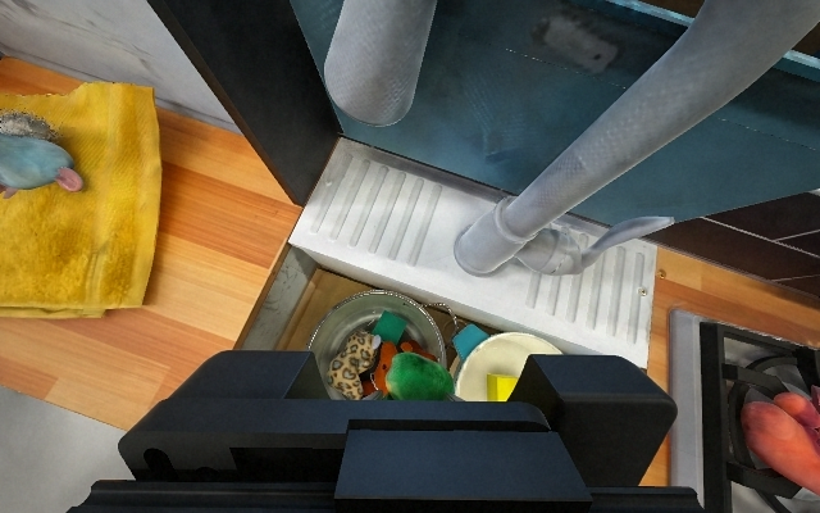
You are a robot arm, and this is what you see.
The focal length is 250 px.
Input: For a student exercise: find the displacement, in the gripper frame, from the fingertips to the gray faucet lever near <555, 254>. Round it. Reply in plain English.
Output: 10 cm right, 7 cm up and 5 cm forward, relative to the hand.
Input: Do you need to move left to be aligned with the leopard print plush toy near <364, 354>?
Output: yes
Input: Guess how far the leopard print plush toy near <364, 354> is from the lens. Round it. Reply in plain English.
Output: The depth is 25 cm.
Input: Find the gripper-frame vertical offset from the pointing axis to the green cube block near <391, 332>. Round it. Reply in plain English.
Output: The gripper's vertical error to the green cube block near <391, 332>, expressed in its own frame, is 5 cm down.
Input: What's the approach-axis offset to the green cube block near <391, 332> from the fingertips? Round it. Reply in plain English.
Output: About 12 cm.
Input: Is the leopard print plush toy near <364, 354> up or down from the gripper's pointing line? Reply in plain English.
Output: For pointing at the leopard print plush toy near <364, 354>, the required vertical shift in the gripper frame is down.
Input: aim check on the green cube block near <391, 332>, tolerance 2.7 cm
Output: no
